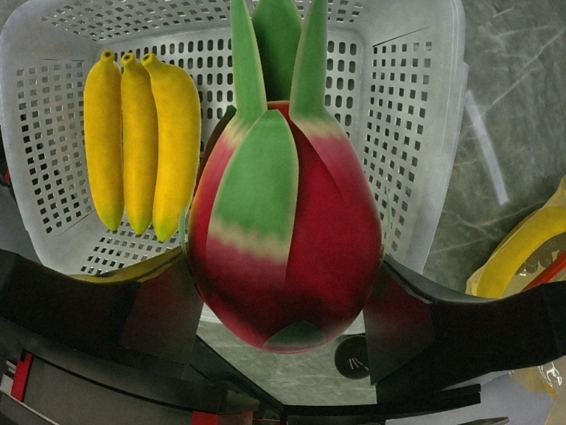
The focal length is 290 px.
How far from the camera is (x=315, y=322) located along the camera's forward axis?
9.6cm

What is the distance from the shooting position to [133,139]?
226mm

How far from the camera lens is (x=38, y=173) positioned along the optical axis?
20.4cm

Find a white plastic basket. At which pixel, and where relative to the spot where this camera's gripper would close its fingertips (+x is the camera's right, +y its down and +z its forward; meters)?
(18, 46), offset (-0.229, -0.153, 0.001)

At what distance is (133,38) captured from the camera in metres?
0.218

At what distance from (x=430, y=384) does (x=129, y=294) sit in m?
0.088

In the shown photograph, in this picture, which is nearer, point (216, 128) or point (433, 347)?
point (433, 347)

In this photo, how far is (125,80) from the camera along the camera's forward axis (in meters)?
0.188

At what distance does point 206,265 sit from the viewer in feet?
0.317

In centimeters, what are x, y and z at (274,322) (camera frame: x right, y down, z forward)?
(-0.3, 3.8, 9.5)

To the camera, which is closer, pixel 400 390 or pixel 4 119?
pixel 400 390

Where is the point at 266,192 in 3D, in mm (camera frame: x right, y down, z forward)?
(-5, -6, 82)

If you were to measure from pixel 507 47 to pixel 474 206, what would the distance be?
0.173 m

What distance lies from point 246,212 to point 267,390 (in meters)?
0.483

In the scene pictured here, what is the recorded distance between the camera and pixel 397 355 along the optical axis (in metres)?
0.083

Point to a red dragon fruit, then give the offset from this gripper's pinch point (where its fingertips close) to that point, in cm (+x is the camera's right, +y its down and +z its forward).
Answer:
(288,240), offset (0.0, -0.2, -5.9)

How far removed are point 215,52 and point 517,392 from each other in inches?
29.49

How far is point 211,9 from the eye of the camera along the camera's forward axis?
0.590 feet

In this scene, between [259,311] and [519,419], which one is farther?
[519,419]
